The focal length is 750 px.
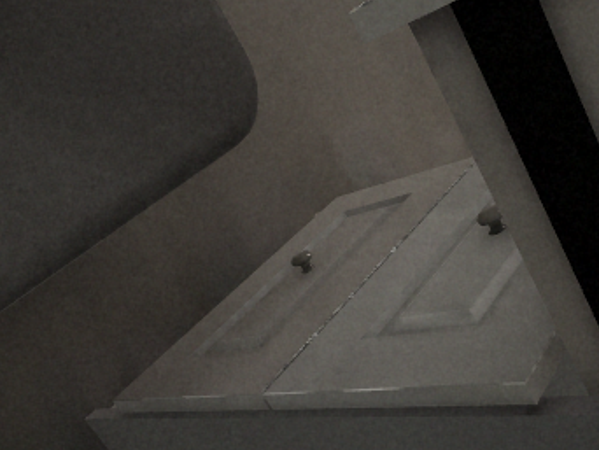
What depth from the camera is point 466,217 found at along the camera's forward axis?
651 mm

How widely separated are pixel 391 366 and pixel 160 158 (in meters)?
0.23

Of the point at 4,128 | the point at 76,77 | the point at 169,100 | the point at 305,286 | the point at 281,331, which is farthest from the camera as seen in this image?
the point at 305,286

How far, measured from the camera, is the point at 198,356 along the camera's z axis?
0.71 metres

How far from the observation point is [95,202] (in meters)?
0.53

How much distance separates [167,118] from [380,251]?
22.8 cm

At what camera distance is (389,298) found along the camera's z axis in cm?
57.9

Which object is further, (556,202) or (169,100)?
(169,100)

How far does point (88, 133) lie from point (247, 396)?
0.713 ft

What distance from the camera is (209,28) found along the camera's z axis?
0.62 metres

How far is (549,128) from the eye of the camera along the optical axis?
31.4 centimetres

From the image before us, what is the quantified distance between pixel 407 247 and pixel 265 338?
0.15 meters

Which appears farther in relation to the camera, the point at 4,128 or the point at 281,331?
the point at 281,331

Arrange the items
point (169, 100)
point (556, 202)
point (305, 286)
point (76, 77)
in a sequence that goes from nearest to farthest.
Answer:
1. point (556, 202)
2. point (76, 77)
3. point (169, 100)
4. point (305, 286)

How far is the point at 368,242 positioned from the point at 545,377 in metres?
0.35

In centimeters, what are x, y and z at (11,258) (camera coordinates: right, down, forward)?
(-17.6, 2.1, 48.4)

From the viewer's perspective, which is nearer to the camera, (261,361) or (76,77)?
(76,77)

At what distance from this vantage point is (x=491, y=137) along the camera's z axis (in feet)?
1.13

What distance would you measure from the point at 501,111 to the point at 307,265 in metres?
0.44

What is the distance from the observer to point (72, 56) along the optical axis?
53.8 cm

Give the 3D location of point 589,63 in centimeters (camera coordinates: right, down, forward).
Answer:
(11.6, -6.5, 29.7)

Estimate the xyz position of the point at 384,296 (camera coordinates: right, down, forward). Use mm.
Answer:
(67, 57, 588)

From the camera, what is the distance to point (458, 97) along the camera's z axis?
1.125 ft
